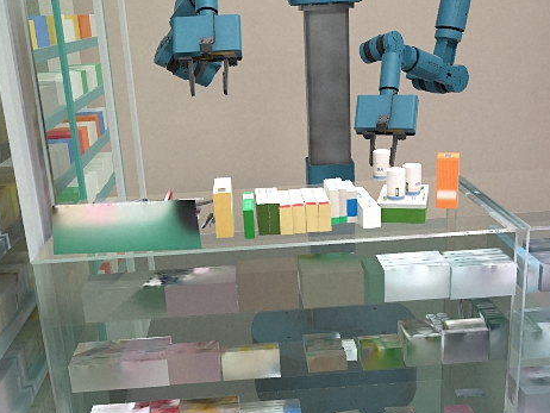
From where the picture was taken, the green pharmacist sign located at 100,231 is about 1.40 metres away.
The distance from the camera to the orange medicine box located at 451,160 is 1.54 metres.
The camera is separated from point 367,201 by 1.51 metres.
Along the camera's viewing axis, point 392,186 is 1.49 metres out.
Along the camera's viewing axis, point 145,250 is 1.40 metres out.
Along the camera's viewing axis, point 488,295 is 1.46 metres out.
